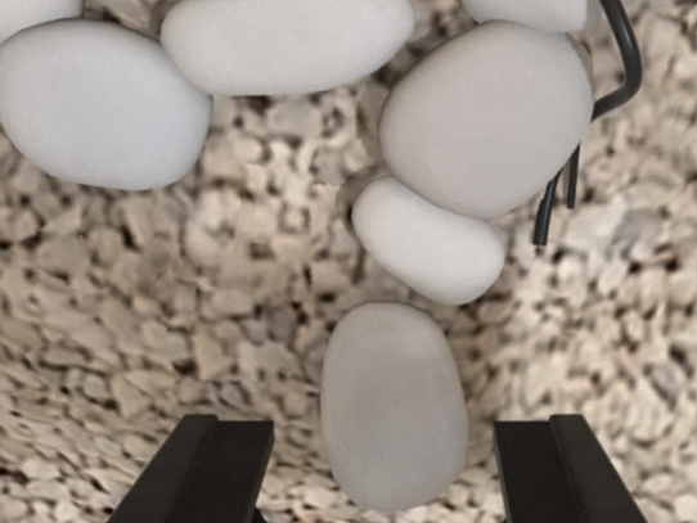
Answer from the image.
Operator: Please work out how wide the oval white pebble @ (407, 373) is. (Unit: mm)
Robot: 21 millimetres
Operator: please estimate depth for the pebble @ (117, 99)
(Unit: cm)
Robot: About 11.8 centimetres from the camera.
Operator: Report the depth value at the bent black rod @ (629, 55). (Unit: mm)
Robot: About 109 millimetres from the camera.
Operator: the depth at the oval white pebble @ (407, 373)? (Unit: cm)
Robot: Its depth is about 13.0 centimetres.
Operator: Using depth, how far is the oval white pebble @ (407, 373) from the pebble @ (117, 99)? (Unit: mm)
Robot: Roughly 52 millimetres in a straight line.
